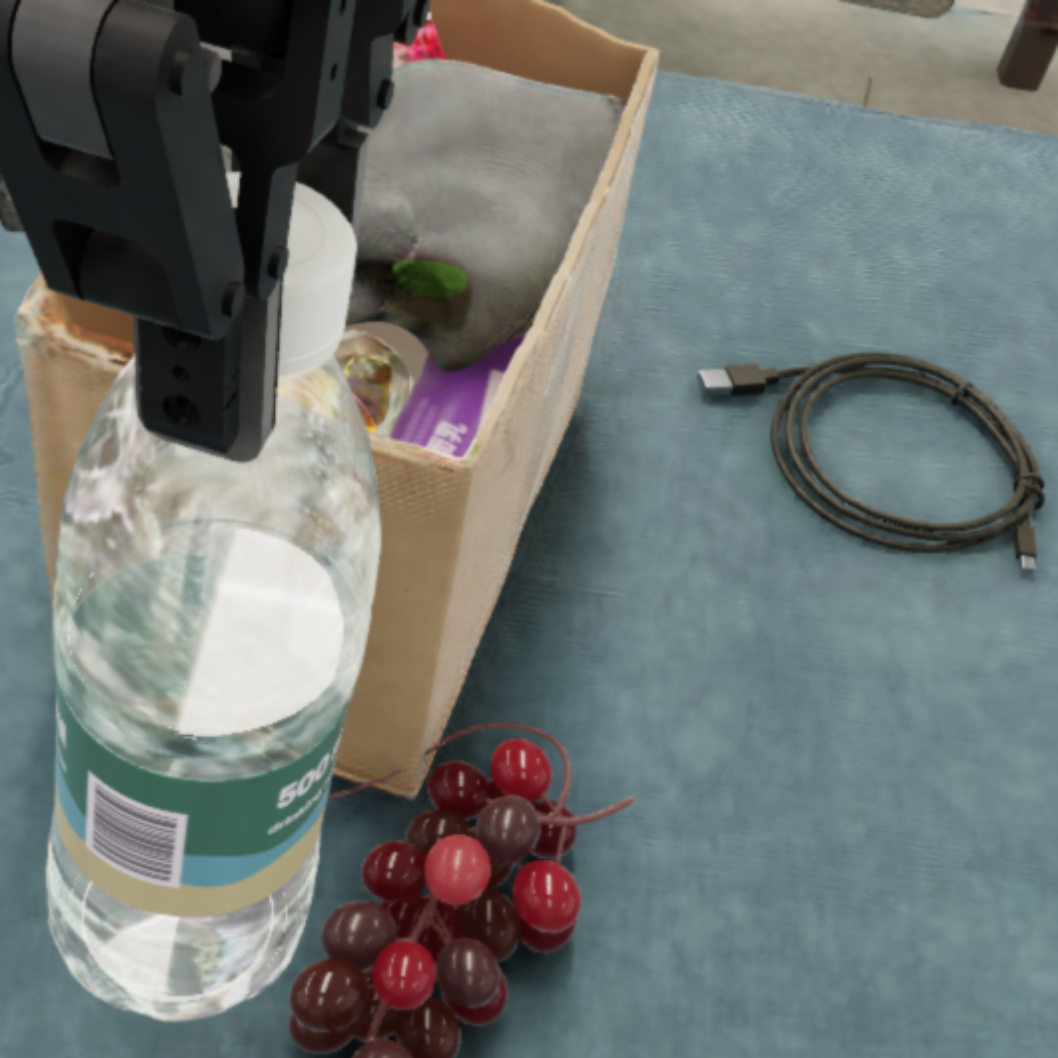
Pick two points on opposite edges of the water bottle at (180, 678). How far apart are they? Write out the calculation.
Actual size ≈ 5.9 cm
Edges: (56, 670), (353, 691)
Apparent size = √((353 - 56)² + (691 - 670)²) = 298 px
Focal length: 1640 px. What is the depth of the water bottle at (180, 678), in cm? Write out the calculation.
Depth = focal length · actual size / apparent size = 1640 · 5.9 / 298 = 32.5 cm
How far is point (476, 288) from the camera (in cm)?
51.5
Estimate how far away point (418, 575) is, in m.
0.467
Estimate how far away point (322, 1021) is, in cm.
44.4
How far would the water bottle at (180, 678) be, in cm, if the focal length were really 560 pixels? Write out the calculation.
Depth = focal length · actual size / apparent size = 560 · 5.9 / 298 = 11.1 cm
